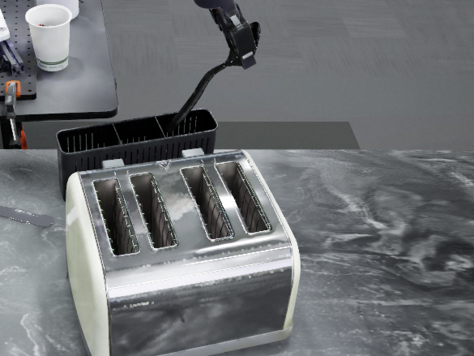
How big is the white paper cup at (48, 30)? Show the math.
Physical size ≈ 13.1 cm
Opposite edges: (48, 4), (48, 71)
Apparent size = 71 - 4 = 67 px
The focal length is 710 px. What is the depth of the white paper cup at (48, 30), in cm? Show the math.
Distance from the camera = focal length * physical size / apparent size = 710 * 13.1 / 67 = 138.8 cm
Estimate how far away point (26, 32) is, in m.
1.503
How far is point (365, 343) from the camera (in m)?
0.996
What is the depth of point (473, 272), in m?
1.112
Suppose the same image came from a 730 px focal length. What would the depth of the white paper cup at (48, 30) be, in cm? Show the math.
Distance from the camera = focal length * physical size / apparent size = 730 * 13.1 / 67 = 142.7 cm
